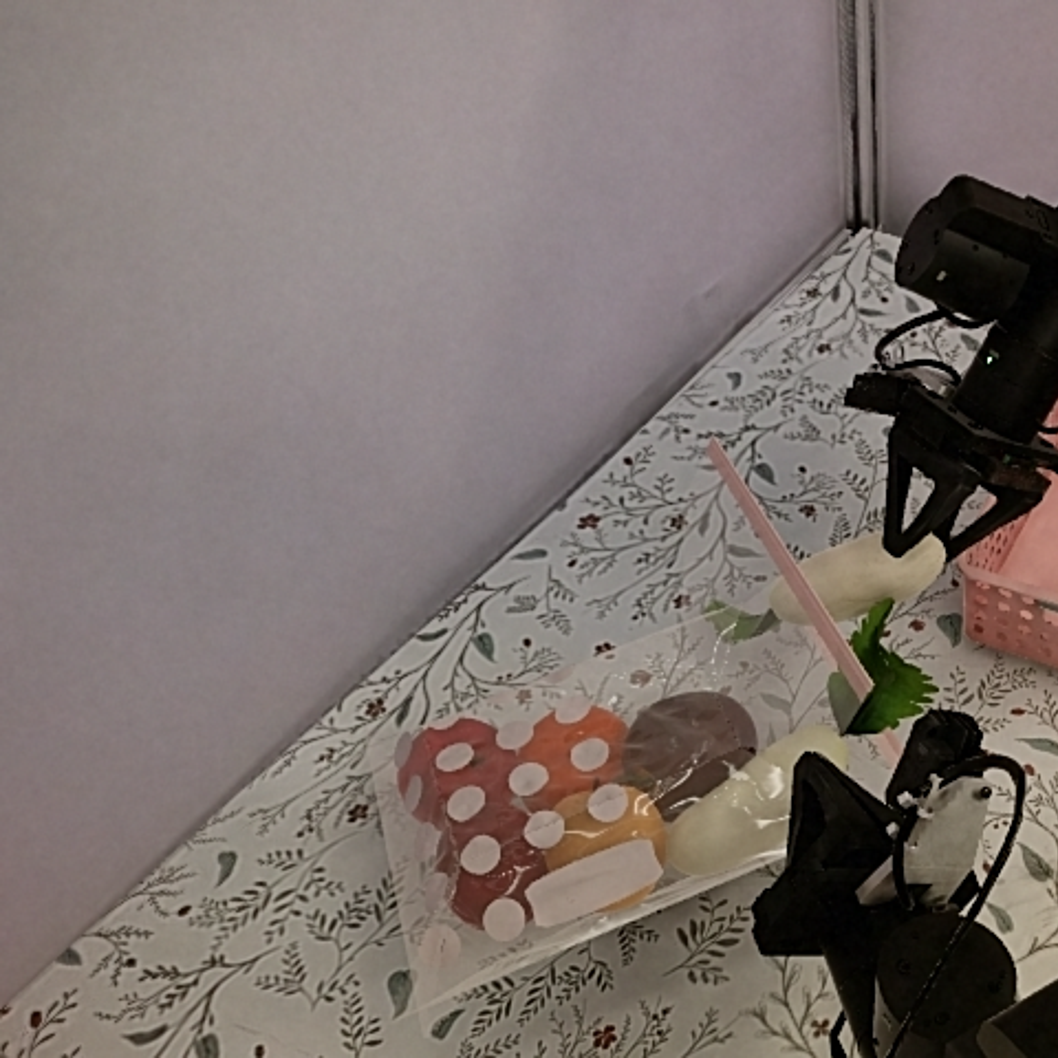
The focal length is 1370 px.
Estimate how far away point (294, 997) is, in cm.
84.9
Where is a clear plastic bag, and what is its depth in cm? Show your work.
Pixel: (499, 810)
Endpoints: (392, 879), (821, 604)
Apparent span = sqrt((821 - 392)^2 + (879 - 604)^2) = 510 px
Real span ≈ 31.4 cm
Distance from the camera = focal length * real span / apparent span = 1370 * 31.4 / 510 = 84.3 cm
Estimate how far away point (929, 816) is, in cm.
62.0
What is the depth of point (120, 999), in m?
0.860
